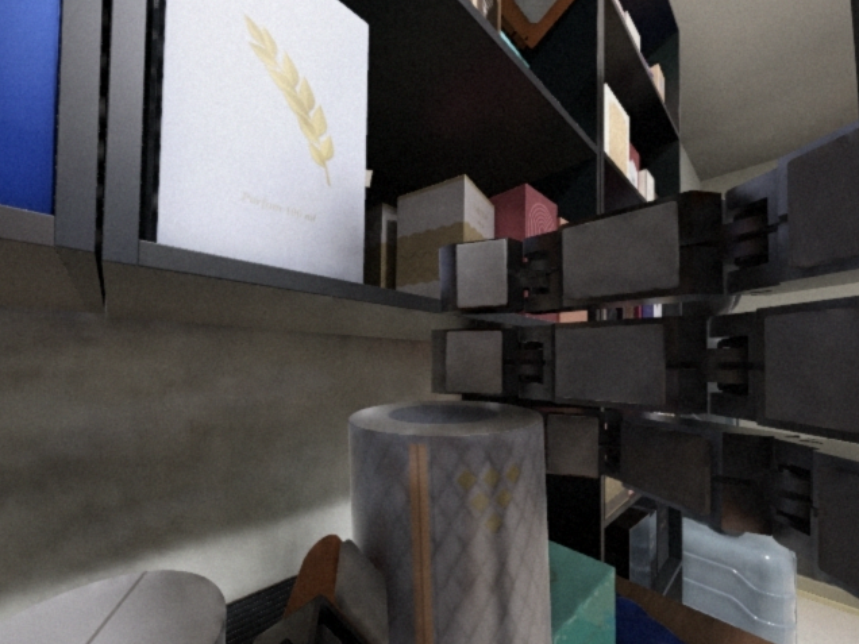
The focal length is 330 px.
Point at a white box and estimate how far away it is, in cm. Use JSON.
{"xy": [276, 200], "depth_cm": 20.8}
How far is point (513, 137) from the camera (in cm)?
46.1
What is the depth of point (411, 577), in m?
0.112
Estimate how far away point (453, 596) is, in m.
0.109
